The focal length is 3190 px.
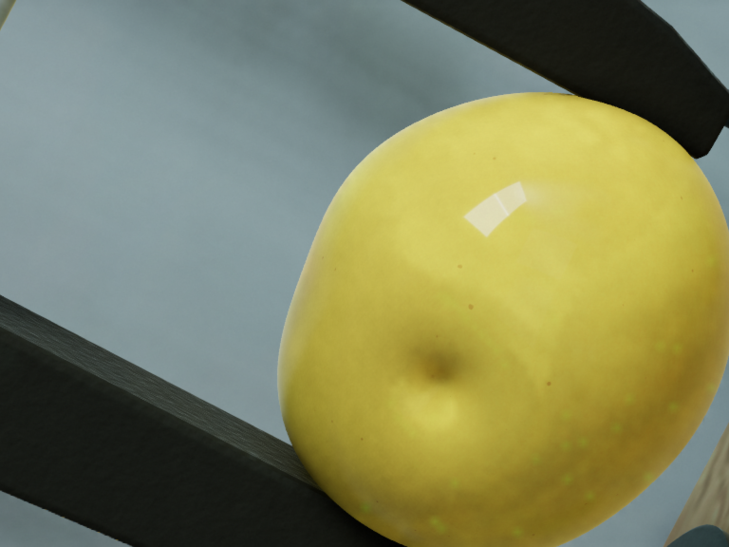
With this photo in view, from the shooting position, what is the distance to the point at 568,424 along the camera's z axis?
16.96 inches

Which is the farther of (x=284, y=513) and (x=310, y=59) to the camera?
(x=310, y=59)

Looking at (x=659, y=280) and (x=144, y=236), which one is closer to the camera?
(x=659, y=280)

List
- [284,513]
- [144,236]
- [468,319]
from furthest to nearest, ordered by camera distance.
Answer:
1. [144,236]
2. [284,513]
3. [468,319]

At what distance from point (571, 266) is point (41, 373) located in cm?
7.9

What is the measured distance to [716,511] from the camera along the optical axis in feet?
3.02

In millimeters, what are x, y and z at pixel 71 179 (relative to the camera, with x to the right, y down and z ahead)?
(-85, -27, 922)

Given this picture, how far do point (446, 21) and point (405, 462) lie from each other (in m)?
0.06

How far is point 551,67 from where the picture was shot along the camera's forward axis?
44.8cm

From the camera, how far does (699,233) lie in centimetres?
43.8

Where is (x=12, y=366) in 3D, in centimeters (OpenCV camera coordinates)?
(-5.0, 1.3, 45.1)

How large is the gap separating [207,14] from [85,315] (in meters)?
0.09

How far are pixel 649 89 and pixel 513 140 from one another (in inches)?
1.05

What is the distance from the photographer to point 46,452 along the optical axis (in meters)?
0.45

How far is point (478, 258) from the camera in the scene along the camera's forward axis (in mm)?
427

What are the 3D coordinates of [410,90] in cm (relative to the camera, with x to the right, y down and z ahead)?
(1.3, -5.3, 93.4)

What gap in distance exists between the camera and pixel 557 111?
0.44 m

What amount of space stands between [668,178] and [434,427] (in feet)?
0.15

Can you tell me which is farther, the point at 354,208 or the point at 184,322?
the point at 184,322

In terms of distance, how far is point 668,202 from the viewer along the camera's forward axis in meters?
0.43

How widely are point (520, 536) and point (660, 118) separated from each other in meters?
0.06

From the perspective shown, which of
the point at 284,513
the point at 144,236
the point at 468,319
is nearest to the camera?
the point at 468,319

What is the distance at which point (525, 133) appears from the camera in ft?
1.43
